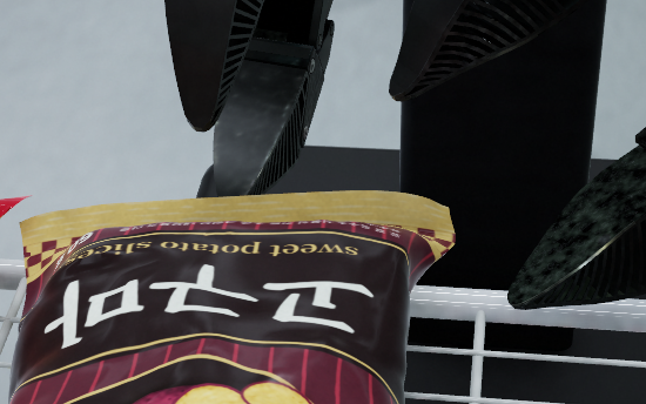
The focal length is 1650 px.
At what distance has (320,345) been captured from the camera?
0.464 metres

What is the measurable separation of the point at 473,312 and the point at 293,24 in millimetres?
133

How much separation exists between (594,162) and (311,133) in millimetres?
705

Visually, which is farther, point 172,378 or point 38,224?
point 38,224

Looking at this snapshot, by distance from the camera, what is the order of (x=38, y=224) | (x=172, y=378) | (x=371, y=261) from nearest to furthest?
1. (x=172, y=378)
2. (x=371, y=261)
3. (x=38, y=224)

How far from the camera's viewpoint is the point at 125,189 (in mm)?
2183

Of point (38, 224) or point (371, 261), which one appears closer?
point (371, 261)

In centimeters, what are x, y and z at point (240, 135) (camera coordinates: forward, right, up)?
(60.5, -3.0, 2.4)

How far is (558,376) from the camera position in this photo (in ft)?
4.529

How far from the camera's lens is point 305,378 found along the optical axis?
1.486ft

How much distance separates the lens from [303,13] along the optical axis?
24.64 inches

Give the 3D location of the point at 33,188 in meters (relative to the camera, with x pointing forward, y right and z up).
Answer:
(2.188, -0.386, 0.018)

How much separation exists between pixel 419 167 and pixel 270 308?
2.762 feet

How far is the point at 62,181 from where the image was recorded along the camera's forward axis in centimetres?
220.1

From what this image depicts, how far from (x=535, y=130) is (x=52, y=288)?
819mm

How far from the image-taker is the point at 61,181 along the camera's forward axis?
2.201 m

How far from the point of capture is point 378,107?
7.702 ft

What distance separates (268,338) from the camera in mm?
468

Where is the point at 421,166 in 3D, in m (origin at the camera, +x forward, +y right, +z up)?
(1.318, 0.078, 0.028)

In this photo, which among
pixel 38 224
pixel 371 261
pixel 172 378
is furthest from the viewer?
pixel 38 224

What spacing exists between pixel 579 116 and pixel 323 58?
669 millimetres

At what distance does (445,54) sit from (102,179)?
5.853 feet
